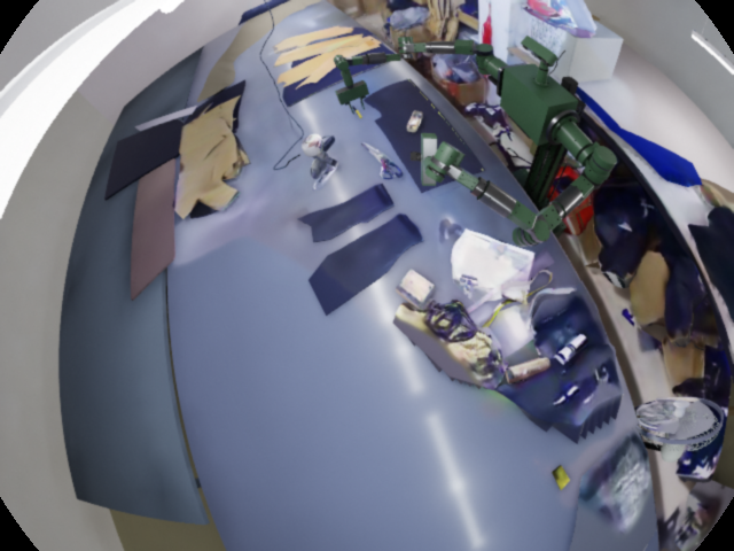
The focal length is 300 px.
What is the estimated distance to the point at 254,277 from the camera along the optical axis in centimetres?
121.2

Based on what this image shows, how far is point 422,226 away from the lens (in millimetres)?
1117

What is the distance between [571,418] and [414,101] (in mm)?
1587

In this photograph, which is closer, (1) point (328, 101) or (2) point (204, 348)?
(2) point (204, 348)

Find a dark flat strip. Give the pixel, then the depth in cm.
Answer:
(319, 219), 122.9 cm

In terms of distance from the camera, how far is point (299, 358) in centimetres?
104.3

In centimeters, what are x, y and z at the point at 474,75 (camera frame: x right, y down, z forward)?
(91.1, -170.0, 199.3)

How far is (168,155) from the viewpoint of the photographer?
1.780 metres

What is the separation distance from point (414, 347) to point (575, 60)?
1909 millimetres

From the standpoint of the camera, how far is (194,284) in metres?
1.286

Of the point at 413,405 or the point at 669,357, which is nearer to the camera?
the point at 413,405

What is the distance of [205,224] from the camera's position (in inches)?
55.41

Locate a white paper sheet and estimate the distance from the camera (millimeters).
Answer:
[479, 278], 992 millimeters

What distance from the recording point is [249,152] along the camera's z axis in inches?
60.32

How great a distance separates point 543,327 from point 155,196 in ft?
7.618

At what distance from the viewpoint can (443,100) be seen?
4.426ft

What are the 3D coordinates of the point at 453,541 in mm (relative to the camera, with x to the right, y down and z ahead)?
(296, 907, 689)

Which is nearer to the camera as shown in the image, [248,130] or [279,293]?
[279,293]

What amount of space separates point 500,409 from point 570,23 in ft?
6.676
